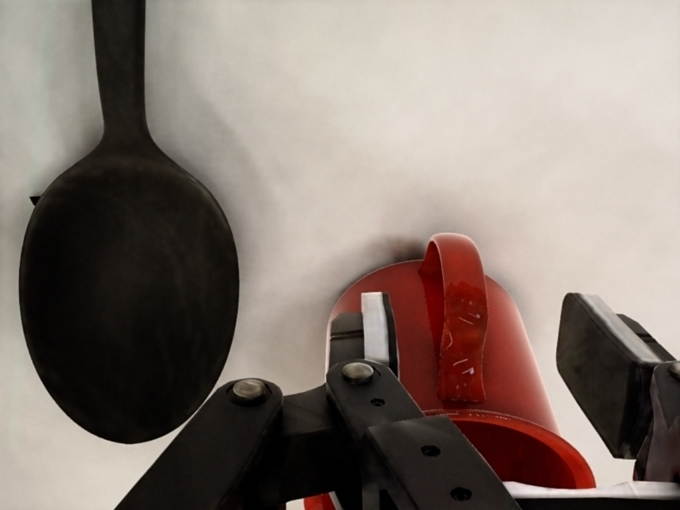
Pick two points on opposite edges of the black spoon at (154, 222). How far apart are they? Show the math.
Real size ≈ 6.4 cm
Edges: (28, 222), (228, 222)
Size in the image = 228 − 28 = 200 px
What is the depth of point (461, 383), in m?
0.20
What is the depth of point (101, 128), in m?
0.23
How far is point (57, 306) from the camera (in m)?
0.24
